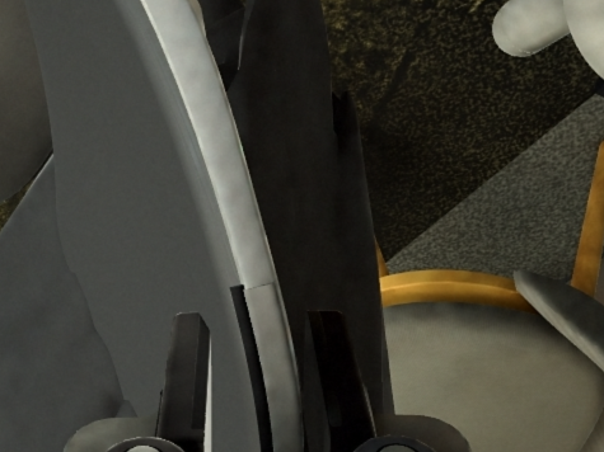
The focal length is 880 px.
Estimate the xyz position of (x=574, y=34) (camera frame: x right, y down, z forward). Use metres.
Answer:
(0.117, -0.082, 0.396)

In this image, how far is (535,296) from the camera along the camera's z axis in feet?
3.804

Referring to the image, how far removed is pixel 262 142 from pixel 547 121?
137.0cm

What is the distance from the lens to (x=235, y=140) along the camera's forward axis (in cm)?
11.9

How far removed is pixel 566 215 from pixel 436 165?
27.4 centimetres

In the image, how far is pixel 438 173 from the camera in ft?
5.152

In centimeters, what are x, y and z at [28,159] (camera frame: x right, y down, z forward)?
(-19.2, -4.7, 60.8)

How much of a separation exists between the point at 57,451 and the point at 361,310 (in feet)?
0.267

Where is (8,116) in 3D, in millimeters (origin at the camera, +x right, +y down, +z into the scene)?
(-195, -73, 575)

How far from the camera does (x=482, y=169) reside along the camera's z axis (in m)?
1.568

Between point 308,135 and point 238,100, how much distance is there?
2.3 cm

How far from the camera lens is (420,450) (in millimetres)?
108

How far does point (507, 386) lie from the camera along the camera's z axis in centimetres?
119.8

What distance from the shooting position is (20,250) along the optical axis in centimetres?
25.6

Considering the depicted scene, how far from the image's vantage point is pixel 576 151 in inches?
60.98

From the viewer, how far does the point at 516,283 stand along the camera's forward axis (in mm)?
1177

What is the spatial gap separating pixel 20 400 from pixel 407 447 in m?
0.141

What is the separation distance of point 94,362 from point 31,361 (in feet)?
0.074
